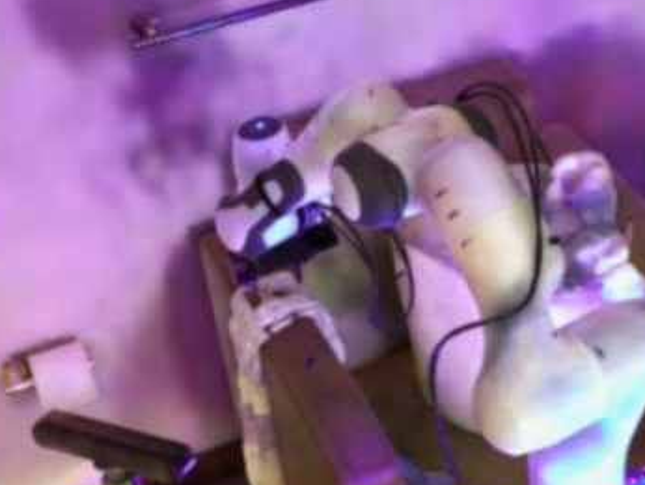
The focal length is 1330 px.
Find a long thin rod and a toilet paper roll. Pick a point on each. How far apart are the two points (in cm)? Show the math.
Long thin rod: at (146, 25), depth ≈ 221.5 cm
Toilet paper roll: at (49, 370), depth ≈ 246.2 cm
Difference in the image plane ≈ 62.6 cm
Depth difference = 246.2 − 221.5 = 24.7 cm
Distance = √(difference in the image plane² + depth difference²) = √(62.6² + 24.7²) = 67.3 cm
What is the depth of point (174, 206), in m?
2.476
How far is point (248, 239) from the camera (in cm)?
188.4
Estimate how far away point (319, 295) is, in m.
2.443
